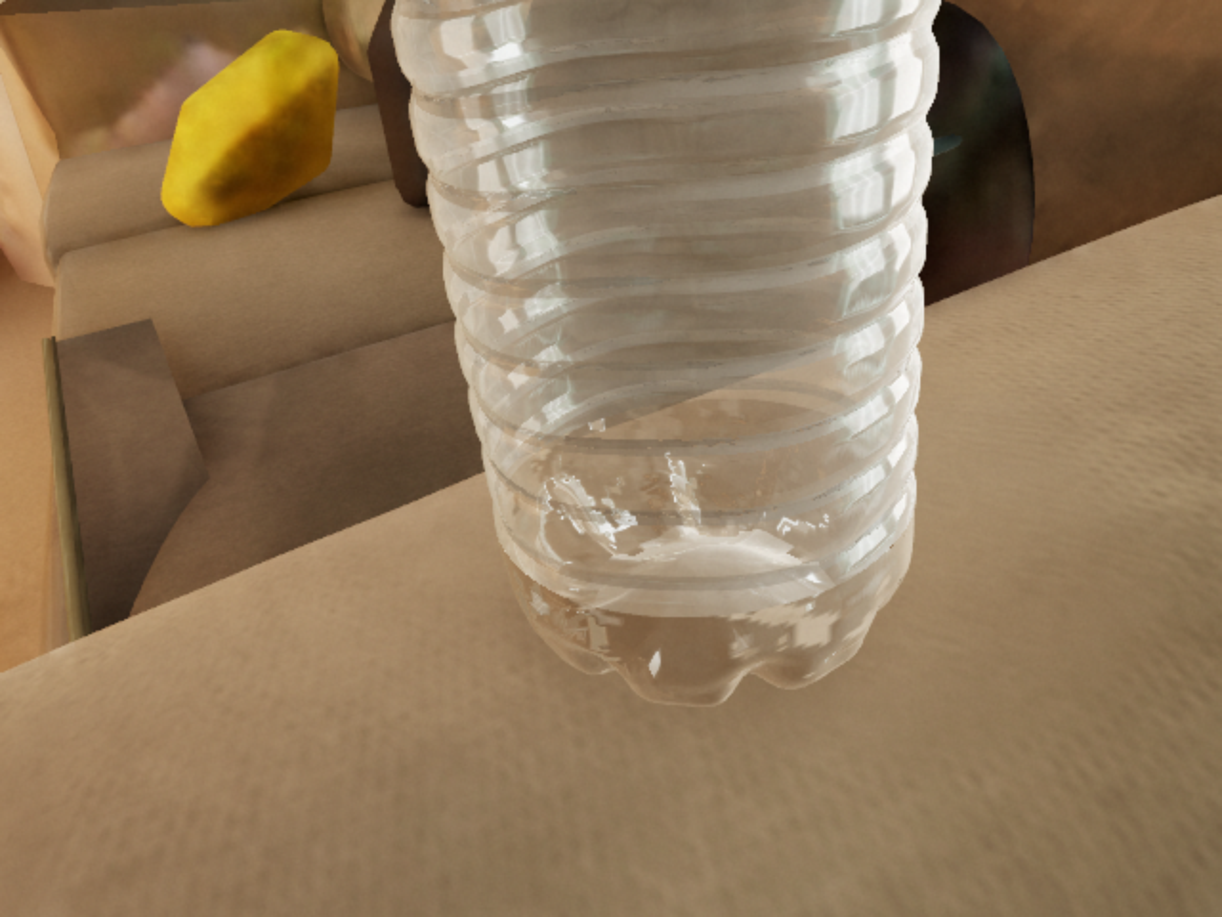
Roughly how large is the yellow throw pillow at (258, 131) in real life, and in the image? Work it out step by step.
Real size ≈ 27.8 cm
Opposite edges: (164, 205), (337, 70)
Apparent size = √((337 - 164)² + (205 - 70)²) = 219 px
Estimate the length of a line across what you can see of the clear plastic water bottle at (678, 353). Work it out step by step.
Real size ≈ 5.7 cm
Opposite edges: (458, 353), (918, 353)
Apparent size = 918 - 458 = 460 px
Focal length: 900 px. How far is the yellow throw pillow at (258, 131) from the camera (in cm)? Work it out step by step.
Depth = focal length × real size / apparent size = 900 × 27.8 / 219 = 114.2 cm
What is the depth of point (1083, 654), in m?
0.137
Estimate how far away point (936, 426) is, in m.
0.191
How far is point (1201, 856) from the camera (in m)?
0.115
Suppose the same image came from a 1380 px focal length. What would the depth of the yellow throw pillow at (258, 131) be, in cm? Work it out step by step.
Depth = focal length × real size / apparent size = 1380 × 27.8 / 219 = 175.2 cm
